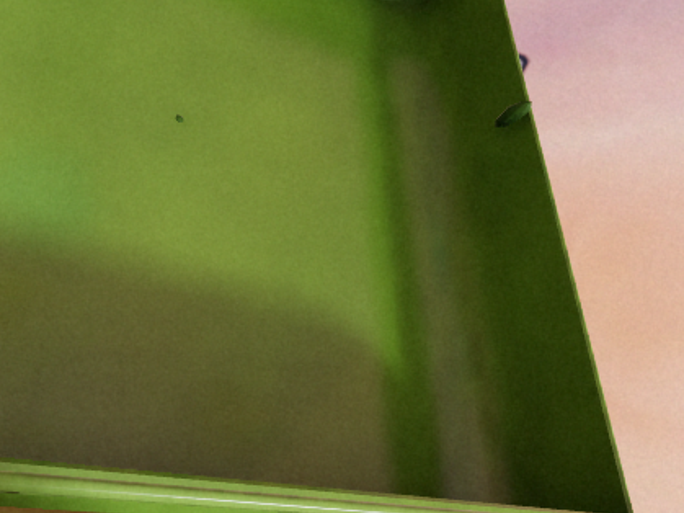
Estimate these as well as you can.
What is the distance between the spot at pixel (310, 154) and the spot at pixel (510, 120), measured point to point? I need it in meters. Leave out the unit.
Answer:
0.062
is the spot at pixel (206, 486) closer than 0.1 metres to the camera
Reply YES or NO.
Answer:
YES
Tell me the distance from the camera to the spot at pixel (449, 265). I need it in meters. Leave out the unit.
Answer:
0.197
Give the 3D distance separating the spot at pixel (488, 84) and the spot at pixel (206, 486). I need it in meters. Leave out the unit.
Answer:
0.177
